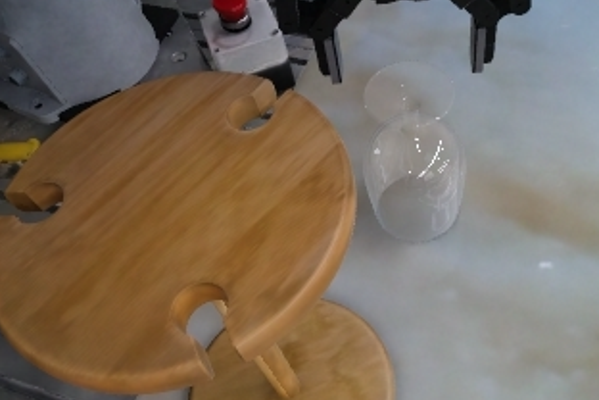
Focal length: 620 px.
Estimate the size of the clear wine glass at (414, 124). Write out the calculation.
Real span ≈ 14.9 cm
Opposite edges: (414, 60), (414, 241)
Apparent span = 241 - 60 = 181 px
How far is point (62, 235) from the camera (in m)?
0.25
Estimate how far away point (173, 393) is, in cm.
48.1
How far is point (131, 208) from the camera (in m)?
0.26
